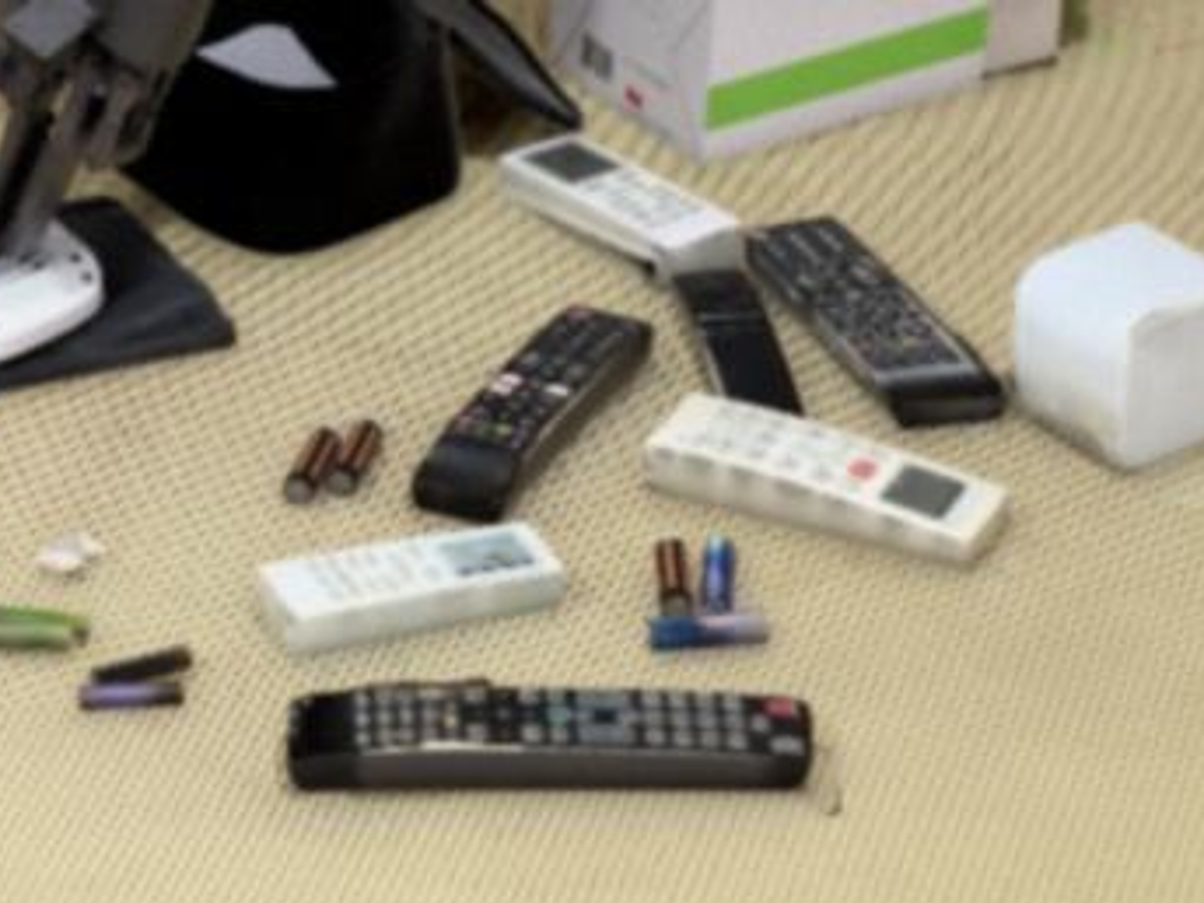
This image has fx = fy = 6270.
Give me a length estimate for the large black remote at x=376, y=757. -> approximately 0.21 m
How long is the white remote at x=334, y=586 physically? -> approximately 0.13 m
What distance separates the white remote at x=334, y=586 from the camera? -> approximately 2.60 m
